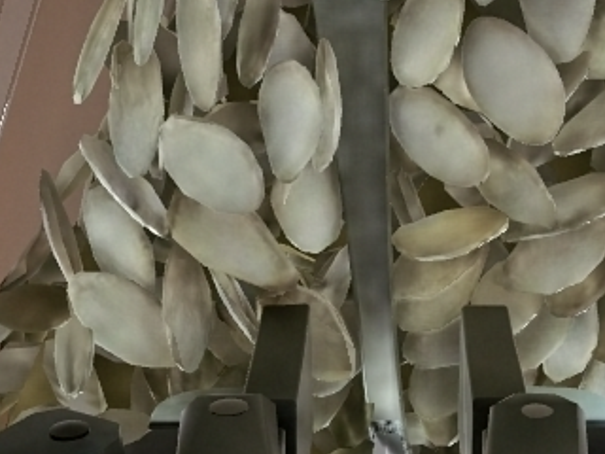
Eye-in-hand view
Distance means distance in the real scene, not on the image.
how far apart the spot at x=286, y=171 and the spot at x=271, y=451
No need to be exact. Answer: Around 2 in.
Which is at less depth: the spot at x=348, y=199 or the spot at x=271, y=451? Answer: That's the spot at x=271, y=451.
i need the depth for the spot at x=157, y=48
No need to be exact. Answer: 8 in, roughly.
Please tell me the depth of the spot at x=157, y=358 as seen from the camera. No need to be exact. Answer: That's 8 in.
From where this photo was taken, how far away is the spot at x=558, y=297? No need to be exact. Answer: It's 8 in away.
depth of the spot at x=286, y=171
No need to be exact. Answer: I'd say 8 in.
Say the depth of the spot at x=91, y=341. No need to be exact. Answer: 8 in or so.
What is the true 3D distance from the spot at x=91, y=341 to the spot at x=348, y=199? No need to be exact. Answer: It comes to 2 in.
